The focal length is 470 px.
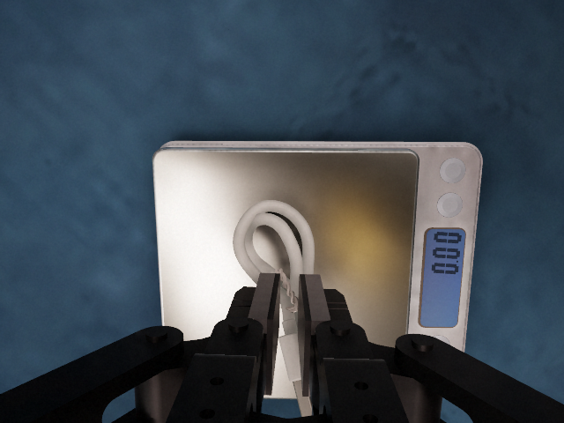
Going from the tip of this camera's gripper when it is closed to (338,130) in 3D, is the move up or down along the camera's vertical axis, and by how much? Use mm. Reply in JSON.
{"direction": "up", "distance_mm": 63}

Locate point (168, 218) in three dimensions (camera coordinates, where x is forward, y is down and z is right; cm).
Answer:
(17.4, 0.3, -4.2)

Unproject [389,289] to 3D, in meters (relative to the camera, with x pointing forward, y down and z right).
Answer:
(0.178, 0.029, 0.041)

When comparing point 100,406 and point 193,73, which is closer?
point 100,406

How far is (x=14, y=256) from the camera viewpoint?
0.198m

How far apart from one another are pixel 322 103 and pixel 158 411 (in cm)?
12.2

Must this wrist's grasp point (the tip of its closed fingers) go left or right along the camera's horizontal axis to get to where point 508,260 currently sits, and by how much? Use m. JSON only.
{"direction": "right", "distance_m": 0.090}

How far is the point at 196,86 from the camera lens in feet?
0.594

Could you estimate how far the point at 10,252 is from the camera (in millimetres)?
198

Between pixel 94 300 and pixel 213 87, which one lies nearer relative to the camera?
pixel 213 87

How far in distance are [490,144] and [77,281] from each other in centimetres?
17.7

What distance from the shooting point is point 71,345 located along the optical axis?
20.7cm

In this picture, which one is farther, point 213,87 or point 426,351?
point 213,87

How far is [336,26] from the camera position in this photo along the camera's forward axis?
0.175 m

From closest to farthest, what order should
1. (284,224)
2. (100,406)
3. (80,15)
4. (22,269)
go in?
(100,406) → (284,224) → (80,15) → (22,269)

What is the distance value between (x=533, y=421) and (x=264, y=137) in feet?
0.432

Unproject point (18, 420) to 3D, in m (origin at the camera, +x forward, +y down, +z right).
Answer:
(0.080, 0.035, -0.044)

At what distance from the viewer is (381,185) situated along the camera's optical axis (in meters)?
0.169

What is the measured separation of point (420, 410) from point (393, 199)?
8.2 centimetres

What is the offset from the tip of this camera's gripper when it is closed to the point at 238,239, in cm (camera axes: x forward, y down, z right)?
(0.9, -2.2, -1.7)

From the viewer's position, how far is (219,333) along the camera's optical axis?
0.365ft

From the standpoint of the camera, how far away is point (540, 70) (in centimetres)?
17.7

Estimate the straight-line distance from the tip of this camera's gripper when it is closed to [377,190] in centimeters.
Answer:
5.4

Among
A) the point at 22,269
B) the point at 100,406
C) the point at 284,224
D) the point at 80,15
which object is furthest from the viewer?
the point at 22,269

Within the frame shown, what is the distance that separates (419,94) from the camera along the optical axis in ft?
0.589

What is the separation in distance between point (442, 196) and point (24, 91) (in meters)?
0.165

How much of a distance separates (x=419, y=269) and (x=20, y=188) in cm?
16.3
